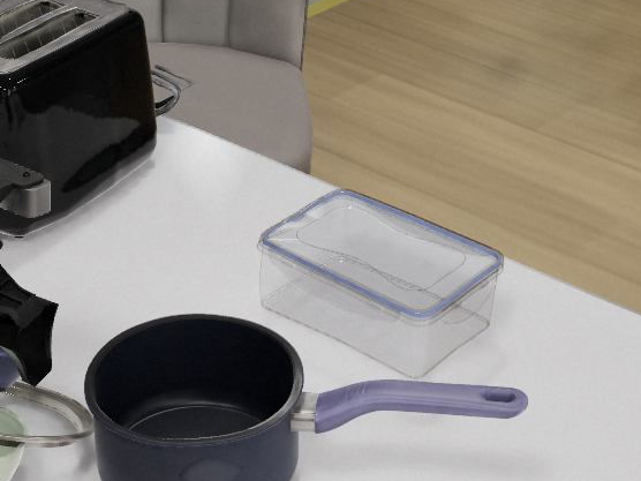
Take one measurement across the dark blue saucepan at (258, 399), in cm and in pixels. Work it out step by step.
True size: about 33.8 cm
Opposite edges: (85, 399), (527, 399)
Size in pixels = 527 - 85 = 442 px
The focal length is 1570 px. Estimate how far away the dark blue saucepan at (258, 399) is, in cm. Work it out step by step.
Distance from the camera = focal length * true size / size in pixels = 1570 * 33.8 / 442 = 120.1 cm
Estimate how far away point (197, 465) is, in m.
1.128
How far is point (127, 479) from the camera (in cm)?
114.6
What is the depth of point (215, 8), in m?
2.557
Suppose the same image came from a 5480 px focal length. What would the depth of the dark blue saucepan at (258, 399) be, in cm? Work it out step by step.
Distance from the camera = focal length * true size / size in pixels = 5480 * 33.8 / 442 = 419.1 cm
